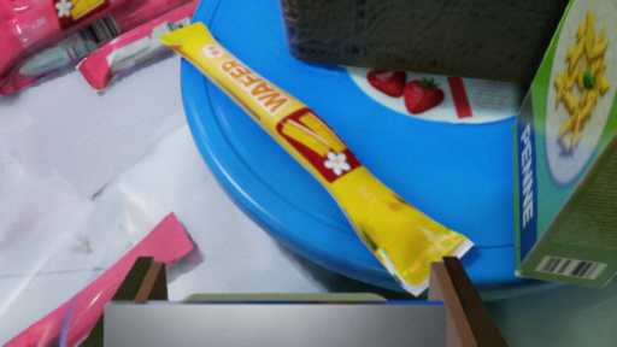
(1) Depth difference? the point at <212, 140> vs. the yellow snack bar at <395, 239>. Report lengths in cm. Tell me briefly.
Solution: by 5.1 cm
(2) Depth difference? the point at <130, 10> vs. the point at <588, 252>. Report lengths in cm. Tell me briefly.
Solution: by 20.3 cm
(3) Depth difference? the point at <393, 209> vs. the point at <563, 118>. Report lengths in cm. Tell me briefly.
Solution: by 4.2 cm
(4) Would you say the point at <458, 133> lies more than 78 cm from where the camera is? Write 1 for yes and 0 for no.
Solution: 0
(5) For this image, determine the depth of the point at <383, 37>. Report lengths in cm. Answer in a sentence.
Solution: It's roughly 34.7 cm from the lens.
